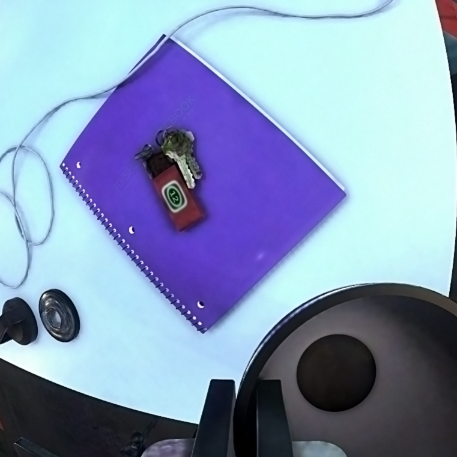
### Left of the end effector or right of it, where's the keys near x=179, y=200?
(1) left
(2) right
(1) left

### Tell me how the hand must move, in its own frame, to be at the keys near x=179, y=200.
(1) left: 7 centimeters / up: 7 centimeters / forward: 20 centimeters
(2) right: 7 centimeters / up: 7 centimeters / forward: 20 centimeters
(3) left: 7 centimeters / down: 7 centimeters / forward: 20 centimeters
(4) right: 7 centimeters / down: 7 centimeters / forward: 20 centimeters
(1) left: 7 centimeters / up: 7 centimeters / forward: 20 centimeters

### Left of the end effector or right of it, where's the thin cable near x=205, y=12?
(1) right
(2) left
(2) left

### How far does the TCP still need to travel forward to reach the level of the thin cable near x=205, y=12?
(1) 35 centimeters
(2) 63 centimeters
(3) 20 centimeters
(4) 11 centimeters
(3) 20 centimeters

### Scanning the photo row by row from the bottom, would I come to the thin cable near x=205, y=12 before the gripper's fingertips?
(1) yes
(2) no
(2) no

